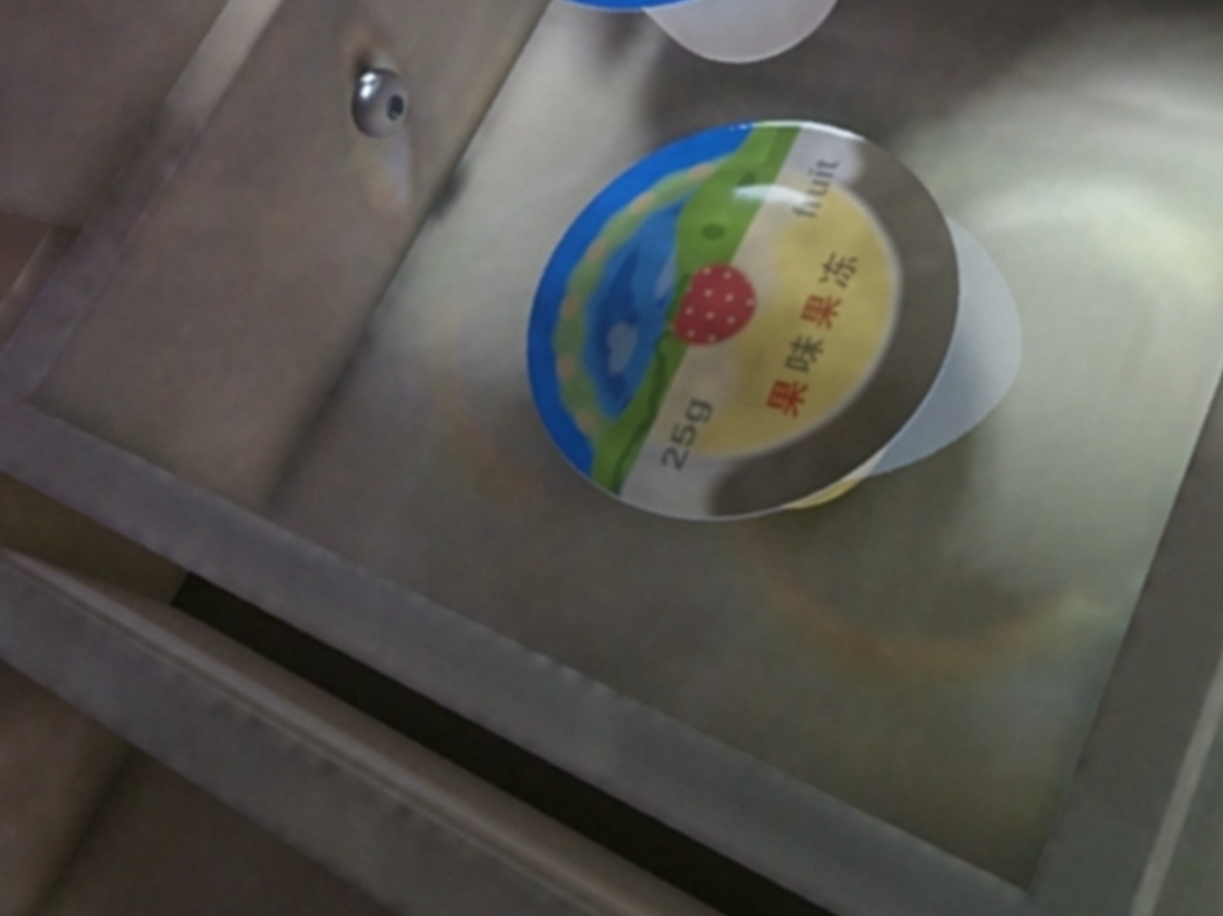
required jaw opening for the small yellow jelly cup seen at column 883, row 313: 2.0 inches
